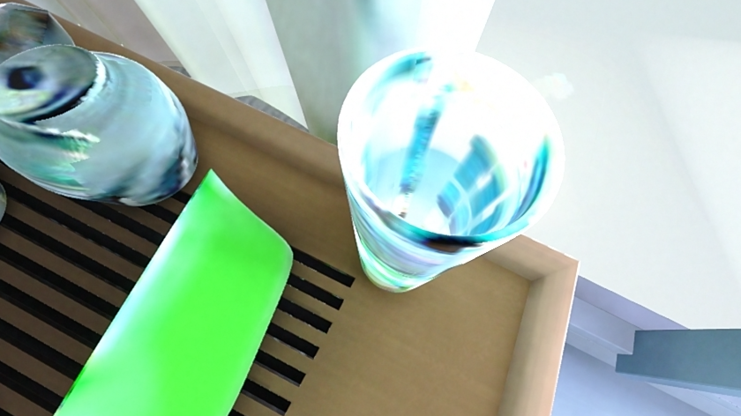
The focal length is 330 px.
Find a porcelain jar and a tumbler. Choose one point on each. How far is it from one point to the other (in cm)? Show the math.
Porcelain jar: at (66, 147), depth ≈ 10.7 cm
Tumbler: at (437, 125), depth ≈ 9.0 cm
Difference across the image ≈ 11.8 cm
Depth difference = 10.7 - 9.0 = 1.7 cm
Total distance = √(difference across the image² + depth difference²) = √(11.8² + 1.7²) = 11.9 cm
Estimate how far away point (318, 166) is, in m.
0.17
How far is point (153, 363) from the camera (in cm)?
8.2
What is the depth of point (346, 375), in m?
0.13
